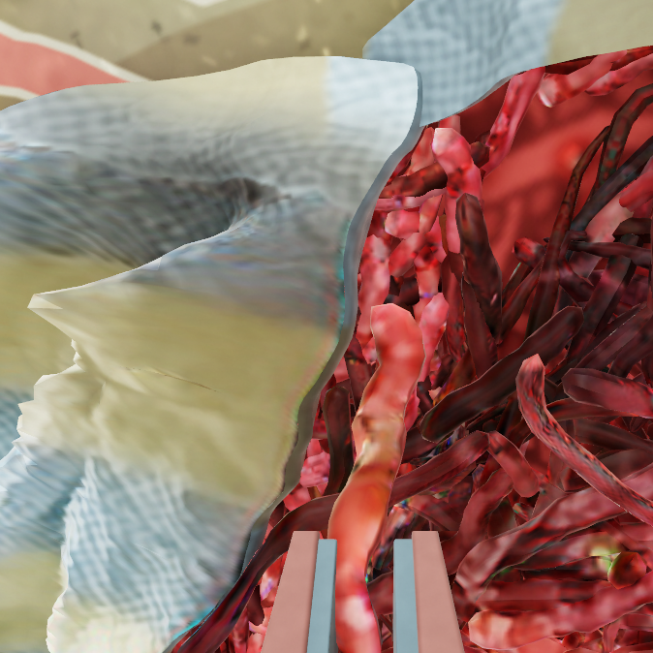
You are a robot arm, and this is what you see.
1. The point at (533, 174) and the point at (196, 186): which of them is farther from the lens? Tell me briefly.
The point at (533, 174) is more distant.
2. Quick sanity check: the point at (171, 648) more than 0.5 meters out from the camera?
No.
3. i need the depth for the point at (182, 144)
Use m. Tell me briefly.
The point at (182, 144) sits about 0.210 meters away.
4. Work out which of the point at (136, 462) and the point at (638, 618) is closer to the camera. Tell me briefly.
The point at (136, 462) sits closer.
